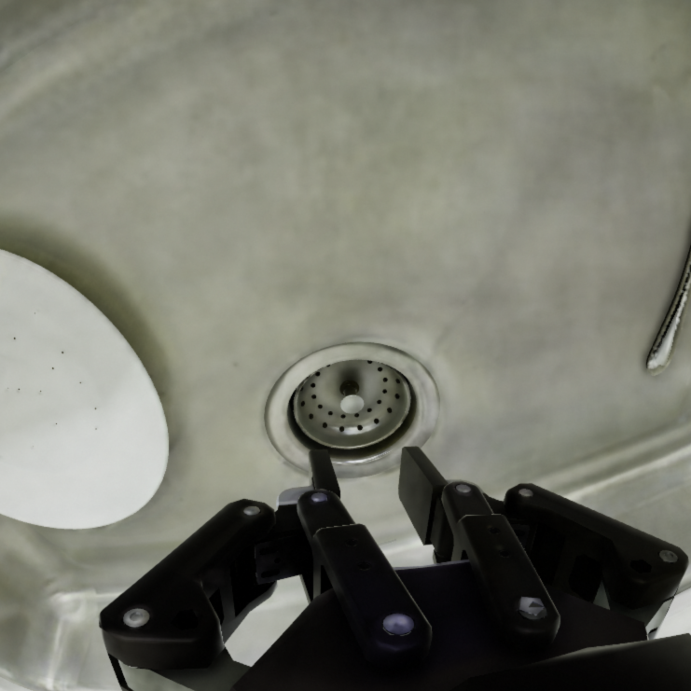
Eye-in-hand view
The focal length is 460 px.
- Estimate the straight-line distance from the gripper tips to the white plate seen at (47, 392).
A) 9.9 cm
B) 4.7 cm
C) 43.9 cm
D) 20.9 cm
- D
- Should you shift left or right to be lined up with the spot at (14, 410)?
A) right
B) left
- B
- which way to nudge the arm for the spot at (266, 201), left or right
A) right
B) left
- B
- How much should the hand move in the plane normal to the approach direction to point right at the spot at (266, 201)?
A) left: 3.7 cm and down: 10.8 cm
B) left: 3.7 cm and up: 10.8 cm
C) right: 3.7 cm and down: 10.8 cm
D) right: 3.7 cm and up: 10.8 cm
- B
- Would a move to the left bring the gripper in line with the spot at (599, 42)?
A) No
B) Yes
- A
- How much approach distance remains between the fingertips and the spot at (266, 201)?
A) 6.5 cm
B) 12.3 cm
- A
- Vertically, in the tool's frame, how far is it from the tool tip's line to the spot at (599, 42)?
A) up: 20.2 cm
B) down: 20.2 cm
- A
